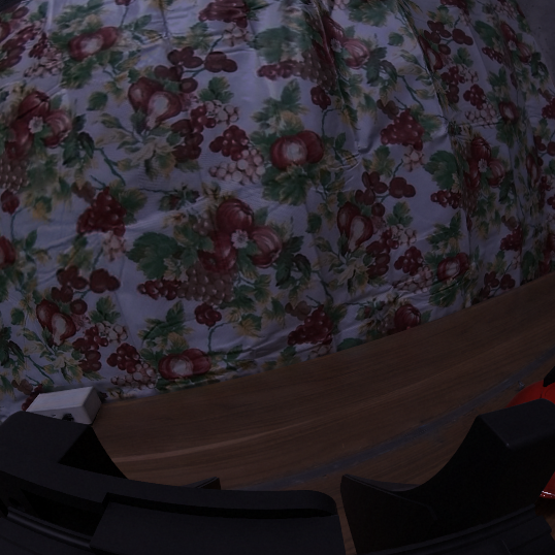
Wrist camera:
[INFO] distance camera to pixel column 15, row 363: 49.5 centimeters
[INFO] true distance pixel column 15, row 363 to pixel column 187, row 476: 44.7 centimeters
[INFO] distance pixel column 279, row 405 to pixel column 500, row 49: 95.9 centimeters
